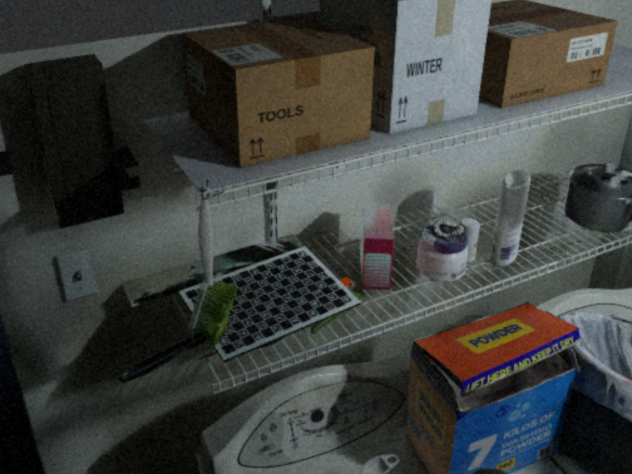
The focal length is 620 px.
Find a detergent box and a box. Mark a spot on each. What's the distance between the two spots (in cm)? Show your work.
Detergent box: pixel (490, 416), depth ≈ 115.1 cm
Box: pixel (273, 72), depth ≈ 97.0 cm
Gap in the image plane ≈ 72.9 cm
Depth gap = 115.1 - 97.0 = 18.1 cm
Distance = sqrt(gap in the image plane^2 + depth gap^2) = sqrt(72.9^2 + 18.1^2) = 75.1 cm
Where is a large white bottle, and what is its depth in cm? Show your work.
Position in the image: (514, 205)
Edge pixels: (502, 265), (518, 170)
Size in pixels = sqrt((518 - 502)^2 + (265 - 170)^2) = 96 px
Actual size ≈ 21.5 cm
Depth = focal length * actual size / size in pixels = 620 * 21.5 / 96 = 138.9 cm
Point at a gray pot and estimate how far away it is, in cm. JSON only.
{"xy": [613, 215], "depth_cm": 147.3}
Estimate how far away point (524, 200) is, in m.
1.337
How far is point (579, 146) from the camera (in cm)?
182.3
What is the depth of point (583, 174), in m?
1.538
